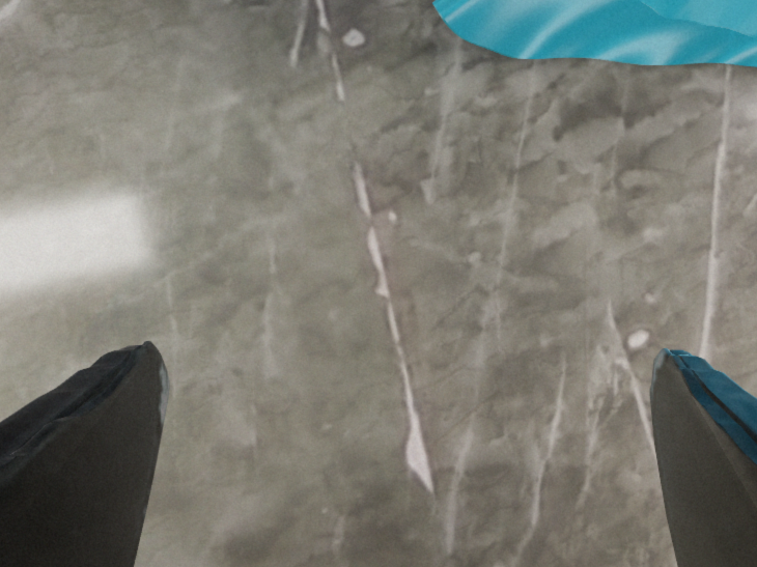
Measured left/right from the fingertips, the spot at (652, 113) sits 87 mm to the right.
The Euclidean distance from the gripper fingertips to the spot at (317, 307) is 176 mm.
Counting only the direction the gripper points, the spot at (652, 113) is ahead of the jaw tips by 179 mm.
